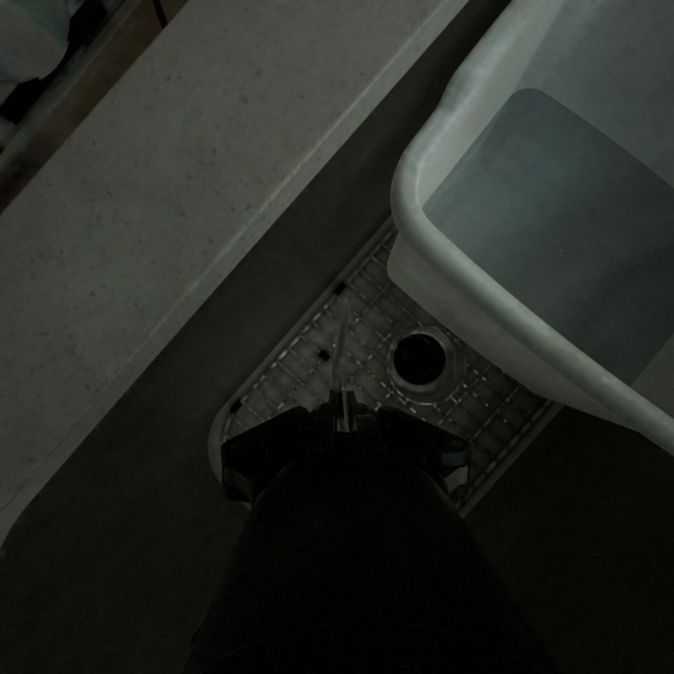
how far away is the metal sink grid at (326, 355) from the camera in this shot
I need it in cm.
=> 32.1 centimeters
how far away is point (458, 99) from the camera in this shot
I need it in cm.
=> 13.8 centimeters
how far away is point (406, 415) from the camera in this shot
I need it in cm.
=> 13.9 centimeters
